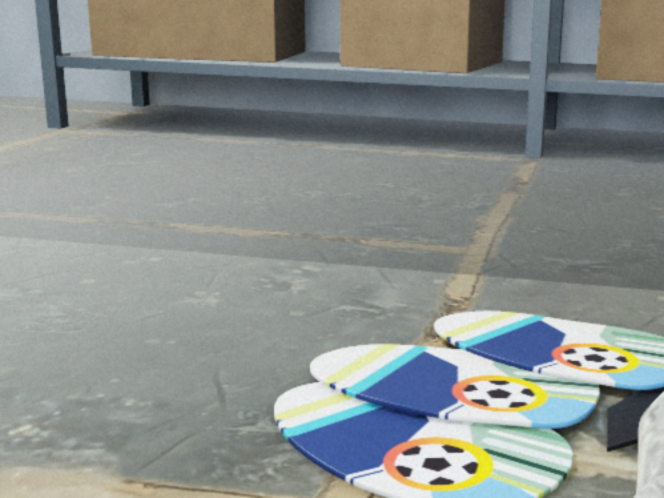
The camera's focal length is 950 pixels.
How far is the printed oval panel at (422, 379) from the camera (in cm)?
87.7
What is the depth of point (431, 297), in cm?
112.6
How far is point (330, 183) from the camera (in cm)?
171.1
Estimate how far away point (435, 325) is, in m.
1.003
